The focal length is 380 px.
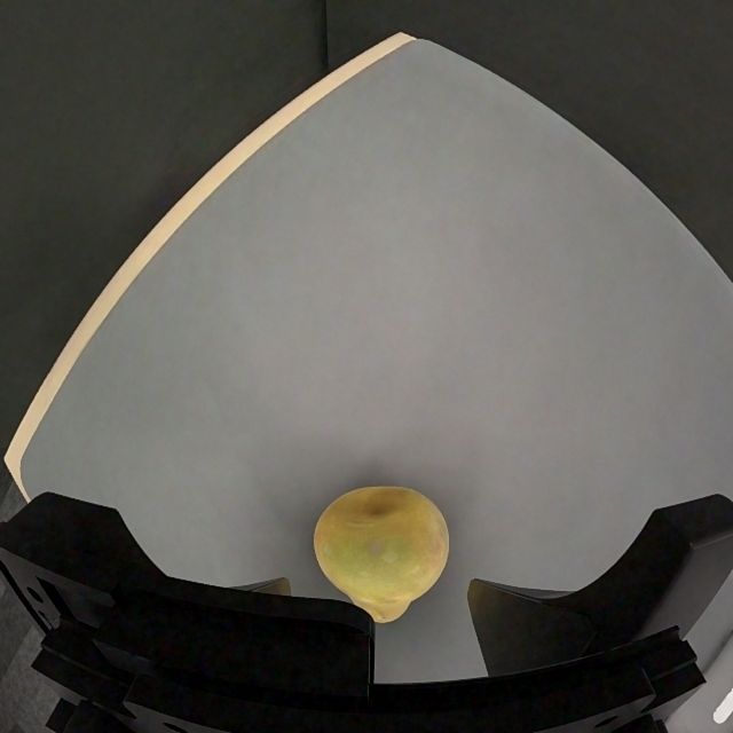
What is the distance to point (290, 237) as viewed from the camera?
255 millimetres

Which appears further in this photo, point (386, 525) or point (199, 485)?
point (199, 485)

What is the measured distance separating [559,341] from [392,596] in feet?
0.637

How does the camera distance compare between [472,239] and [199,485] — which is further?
[472,239]

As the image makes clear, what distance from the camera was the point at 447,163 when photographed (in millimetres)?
262

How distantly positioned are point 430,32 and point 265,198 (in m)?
0.454

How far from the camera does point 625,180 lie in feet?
0.852

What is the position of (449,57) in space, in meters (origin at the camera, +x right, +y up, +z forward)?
(0.083, 0.307, 0.283)

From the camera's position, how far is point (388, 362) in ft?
0.790

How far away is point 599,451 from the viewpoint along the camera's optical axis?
228 mm

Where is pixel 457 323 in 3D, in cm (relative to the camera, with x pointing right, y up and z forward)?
(6.0, 2.8, 24.3)

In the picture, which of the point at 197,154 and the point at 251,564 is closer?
the point at 251,564

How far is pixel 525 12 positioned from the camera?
295mm

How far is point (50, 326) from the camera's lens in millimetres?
542

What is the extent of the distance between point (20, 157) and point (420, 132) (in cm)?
51.5

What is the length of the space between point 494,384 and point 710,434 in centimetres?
21.7

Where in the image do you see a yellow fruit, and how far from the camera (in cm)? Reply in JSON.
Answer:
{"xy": [354, 541], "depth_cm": 16.4}

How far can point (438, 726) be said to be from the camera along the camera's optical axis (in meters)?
0.020
